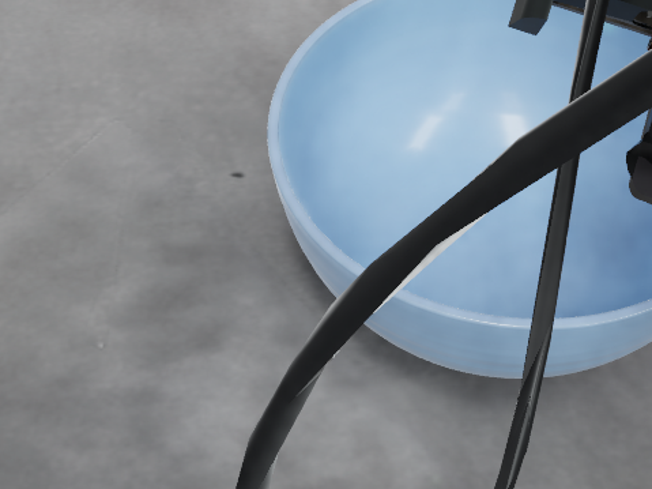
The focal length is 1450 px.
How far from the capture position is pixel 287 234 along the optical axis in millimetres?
440

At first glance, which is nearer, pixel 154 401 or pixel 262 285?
pixel 154 401

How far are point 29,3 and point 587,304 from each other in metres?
0.226

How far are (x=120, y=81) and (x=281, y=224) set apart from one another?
84 millimetres

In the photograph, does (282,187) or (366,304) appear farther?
(282,187)

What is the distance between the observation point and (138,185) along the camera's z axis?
452 mm

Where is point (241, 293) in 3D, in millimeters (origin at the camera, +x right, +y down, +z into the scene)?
(-25, 14, 425)

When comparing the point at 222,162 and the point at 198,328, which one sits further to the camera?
the point at 222,162

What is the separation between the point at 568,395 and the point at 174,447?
0.109m

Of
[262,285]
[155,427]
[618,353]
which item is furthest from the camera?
[262,285]

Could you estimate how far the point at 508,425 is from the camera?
1.297 feet

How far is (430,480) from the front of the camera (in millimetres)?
384

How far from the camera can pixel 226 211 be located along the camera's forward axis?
44.6 cm

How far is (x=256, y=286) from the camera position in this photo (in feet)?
1.399

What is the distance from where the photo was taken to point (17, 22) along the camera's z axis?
19.77 inches

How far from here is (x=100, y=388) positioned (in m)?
0.402

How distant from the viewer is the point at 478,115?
0.451m

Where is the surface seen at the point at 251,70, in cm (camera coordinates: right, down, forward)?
(-2.5, -5.9, 48.7)

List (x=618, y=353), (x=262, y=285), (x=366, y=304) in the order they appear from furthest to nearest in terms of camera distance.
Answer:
(x=262, y=285)
(x=618, y=353)
(x=366, y=304)

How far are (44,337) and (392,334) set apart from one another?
0.106 metres

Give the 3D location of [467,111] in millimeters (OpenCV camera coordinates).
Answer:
(44, -42, 451)

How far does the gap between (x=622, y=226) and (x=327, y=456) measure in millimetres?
116

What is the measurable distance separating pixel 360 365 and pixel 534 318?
198 mm
